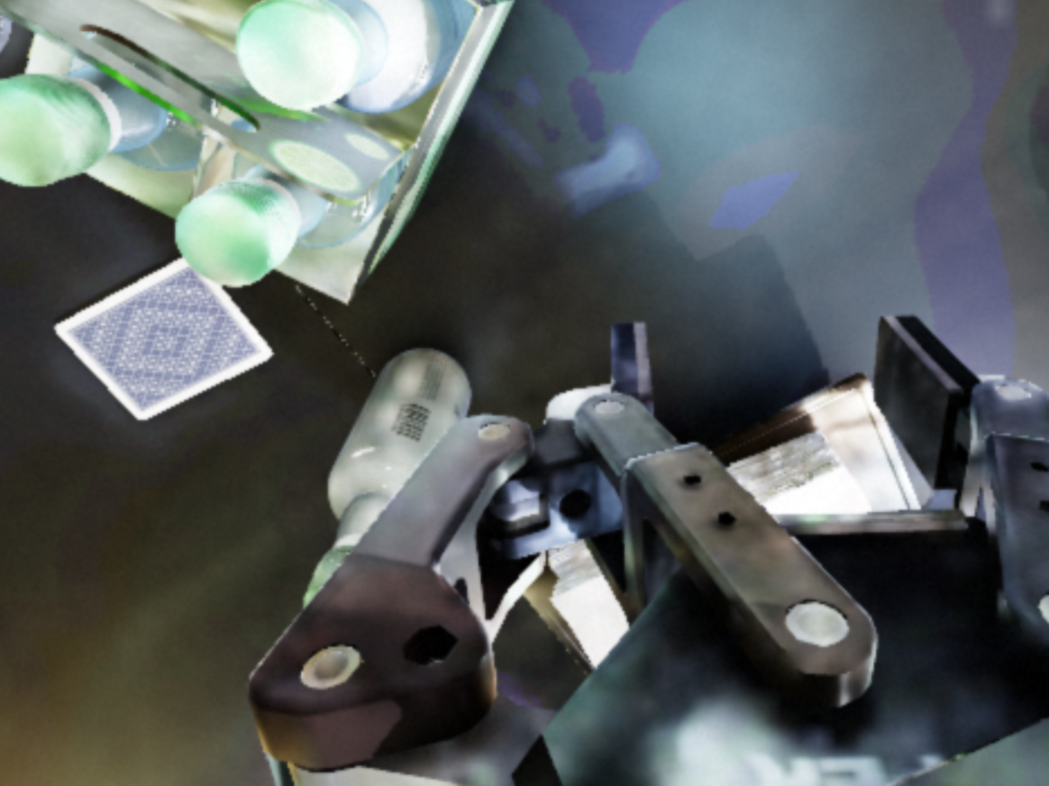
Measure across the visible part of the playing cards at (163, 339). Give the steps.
True size: about 6.4 cm
Endpoints: (133, 283), (193, 394)
Apparent size = sqrt((193 - 133)^2 + (394 - 283)^2) = 126 px
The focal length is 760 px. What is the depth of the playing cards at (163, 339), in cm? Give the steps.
Distance from the camera = focal length * true size / apparent size = 760 * 6.4 / 126 = 38.6 cm
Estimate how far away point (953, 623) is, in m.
0.083
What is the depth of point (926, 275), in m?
0.397
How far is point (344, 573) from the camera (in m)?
0.090
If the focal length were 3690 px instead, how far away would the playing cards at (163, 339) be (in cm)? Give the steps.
Distance from the camera = focal length * true size / apparent size = 3690 * 6.4 / 126 = 187.4 cm
